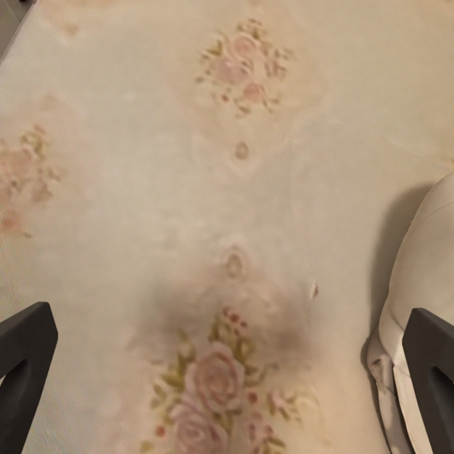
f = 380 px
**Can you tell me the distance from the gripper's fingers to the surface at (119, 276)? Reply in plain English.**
36.3 centimeters from the fingertips.

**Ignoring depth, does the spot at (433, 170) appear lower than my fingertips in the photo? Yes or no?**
No.

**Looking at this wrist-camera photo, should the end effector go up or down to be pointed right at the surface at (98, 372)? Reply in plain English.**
Direction: down.

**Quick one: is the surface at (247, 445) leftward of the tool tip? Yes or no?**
no

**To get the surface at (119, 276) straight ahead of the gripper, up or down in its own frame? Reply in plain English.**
Move the gripper down.

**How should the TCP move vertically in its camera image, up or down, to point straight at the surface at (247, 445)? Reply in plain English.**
Move down in the image.

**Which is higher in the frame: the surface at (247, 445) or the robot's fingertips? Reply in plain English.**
In the frame, the robot's fingertips appear higher than the surface at (247, 445).

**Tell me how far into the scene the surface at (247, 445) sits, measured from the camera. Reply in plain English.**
35.3 centimeters or so.

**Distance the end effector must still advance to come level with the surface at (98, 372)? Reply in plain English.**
18.3 centimeters in the pointing direction.

